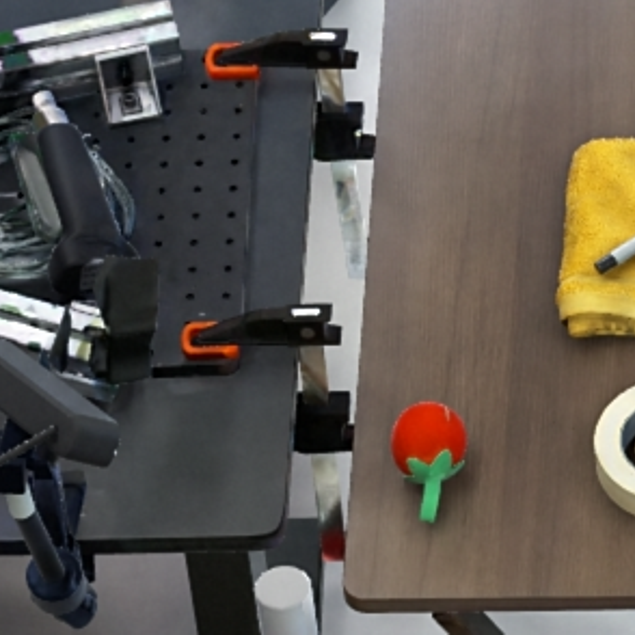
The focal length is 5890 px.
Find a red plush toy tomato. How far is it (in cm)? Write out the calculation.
Location: (422, 435)
Opposite edges: (390, 440), (453, 473)
Span in pixels = √((453 − 390)² + (473 − 440)²) = 71 px
Physical span ≈ 4.8 cm
Depth = focal length × physical span ÷ span in pixels = 5890 × 4.8 ÷ 71 = 398.2 cm
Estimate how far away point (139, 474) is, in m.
4.00
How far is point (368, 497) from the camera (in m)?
4.06
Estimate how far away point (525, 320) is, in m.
4.17
